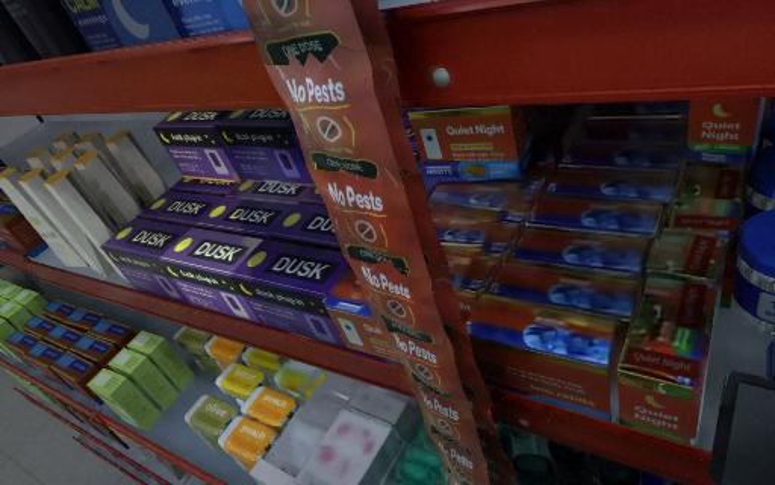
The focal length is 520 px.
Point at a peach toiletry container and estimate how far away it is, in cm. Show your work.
Pixel: (282, 411)
Edge pixels: (262, 422), (278, 391)
Apparent span = √((278 - 262)² + (422 - 391)²) = 35 px
Actual span ≈ 5.5 cm
Distance = focal length × actual span / apparent span = 520 × 5.5 / 35 = 81.7 cm
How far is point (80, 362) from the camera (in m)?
1.067
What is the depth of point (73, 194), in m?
0.691
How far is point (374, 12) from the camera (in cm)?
22.9
